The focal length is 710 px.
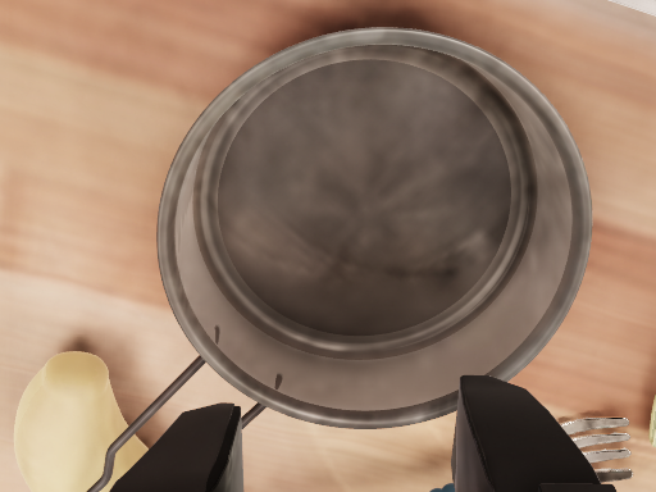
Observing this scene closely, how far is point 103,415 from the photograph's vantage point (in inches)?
7.46

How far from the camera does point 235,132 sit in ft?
0.57

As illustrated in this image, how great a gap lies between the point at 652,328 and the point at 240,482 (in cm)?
13.5

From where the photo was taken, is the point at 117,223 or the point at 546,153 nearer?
the point at 546,153

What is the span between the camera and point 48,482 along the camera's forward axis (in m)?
0.18

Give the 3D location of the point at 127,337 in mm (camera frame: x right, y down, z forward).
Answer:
(-57, 26, 201)

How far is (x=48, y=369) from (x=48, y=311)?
19 millimetres

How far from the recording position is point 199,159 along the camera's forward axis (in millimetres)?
174

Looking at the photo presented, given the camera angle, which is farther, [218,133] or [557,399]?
[557,399]

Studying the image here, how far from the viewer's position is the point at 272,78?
0.17 m

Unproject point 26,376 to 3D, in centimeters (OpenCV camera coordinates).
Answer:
(-8.8, 3.8, 20.6)

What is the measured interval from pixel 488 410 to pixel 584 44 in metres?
0.10

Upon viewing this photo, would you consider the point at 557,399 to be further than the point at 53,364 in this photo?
Yes

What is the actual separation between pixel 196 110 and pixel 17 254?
64 mm

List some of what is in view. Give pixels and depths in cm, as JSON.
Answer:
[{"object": "fork", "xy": [623, 422], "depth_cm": 21.5}, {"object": "round metal container", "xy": [443, 253], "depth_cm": 19.1}]

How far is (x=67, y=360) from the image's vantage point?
0.614ft

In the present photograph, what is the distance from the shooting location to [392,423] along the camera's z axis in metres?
0.18

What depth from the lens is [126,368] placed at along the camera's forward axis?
206mm
